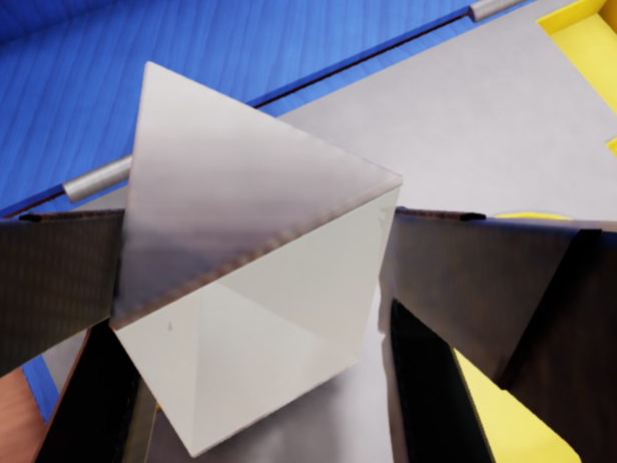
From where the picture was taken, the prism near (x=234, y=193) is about 6.5 centimetres away.
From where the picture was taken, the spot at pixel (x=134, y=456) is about 7.2 centimetres away.
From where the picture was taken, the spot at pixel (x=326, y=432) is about 12.0 centimetres away.
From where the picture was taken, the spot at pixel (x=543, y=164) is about 14.7 centimetres away.
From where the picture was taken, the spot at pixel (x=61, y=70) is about 14.1 centimetres away.
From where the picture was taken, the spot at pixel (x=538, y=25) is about 16.2 centimetres away.
